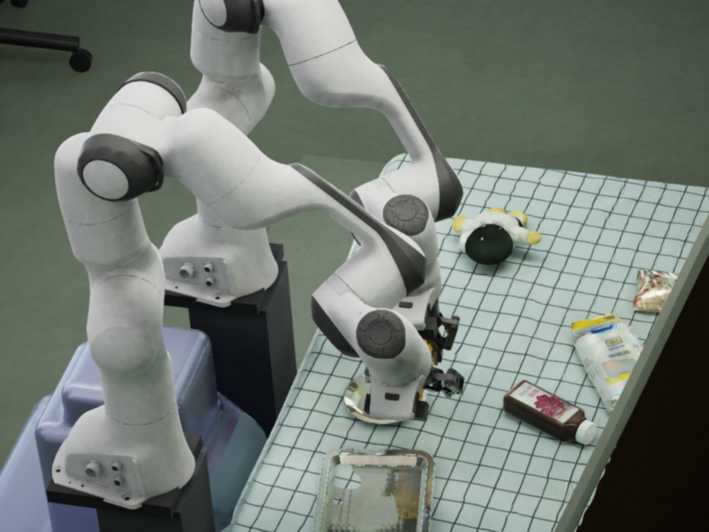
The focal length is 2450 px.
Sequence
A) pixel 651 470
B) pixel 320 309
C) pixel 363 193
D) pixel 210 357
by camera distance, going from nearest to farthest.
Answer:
pixel 651 470, pixel 320 309, pixel 363 193, pixel 210 357

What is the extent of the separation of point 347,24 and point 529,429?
719mm

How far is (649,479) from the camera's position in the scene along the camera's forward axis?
8.539 feet

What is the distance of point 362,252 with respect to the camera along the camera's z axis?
137.27 inches

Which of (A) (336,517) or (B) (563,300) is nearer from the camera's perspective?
(A) (336,517)

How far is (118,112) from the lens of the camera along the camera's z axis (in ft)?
11.10

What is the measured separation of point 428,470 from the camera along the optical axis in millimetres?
3818

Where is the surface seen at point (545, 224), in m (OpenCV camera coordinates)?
(0.337, -0.073, 4.323)

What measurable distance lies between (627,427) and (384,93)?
1.36 metres

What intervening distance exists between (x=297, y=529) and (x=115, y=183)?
70.0 cm

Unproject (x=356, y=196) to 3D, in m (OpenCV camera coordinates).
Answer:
(0.004, -0.106, 3.731)

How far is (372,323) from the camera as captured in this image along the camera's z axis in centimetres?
340.9

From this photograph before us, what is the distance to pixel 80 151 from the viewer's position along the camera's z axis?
336.8 centimetres

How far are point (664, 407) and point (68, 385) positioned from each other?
1.62 metres

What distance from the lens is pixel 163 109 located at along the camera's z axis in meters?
3.41

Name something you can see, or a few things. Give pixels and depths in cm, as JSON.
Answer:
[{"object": "plush doll", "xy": [481, 235], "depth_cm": 418.8}, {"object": "dark brown bottle", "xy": [557, 420], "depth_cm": 386.4}, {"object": "tray", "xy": [404, 497], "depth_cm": 379.5}]

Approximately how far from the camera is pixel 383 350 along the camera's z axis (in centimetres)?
340.3

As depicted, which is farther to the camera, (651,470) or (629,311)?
(629,311)
